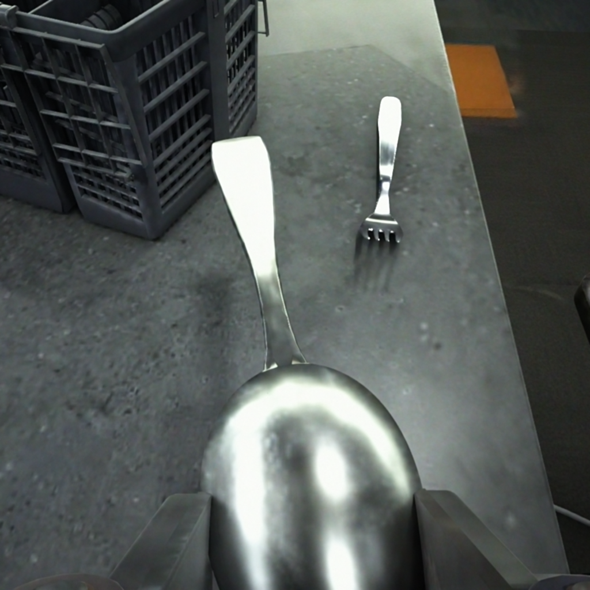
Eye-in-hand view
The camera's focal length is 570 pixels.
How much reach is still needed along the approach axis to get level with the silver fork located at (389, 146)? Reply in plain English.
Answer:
The approach depth from the fingertips to the silver fork located at (389, 146) is about 26.7 centimetres.
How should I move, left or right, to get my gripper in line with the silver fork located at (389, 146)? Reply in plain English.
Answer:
Aligning the TCP with the silver fork located at (389, 146) requires a shift to the right.
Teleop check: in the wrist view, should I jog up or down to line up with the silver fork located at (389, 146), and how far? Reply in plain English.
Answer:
The up/down offset of the silver fork located at (389, 146) from the tool axis, in the end effector's frame, is 15.9 centimetres up.
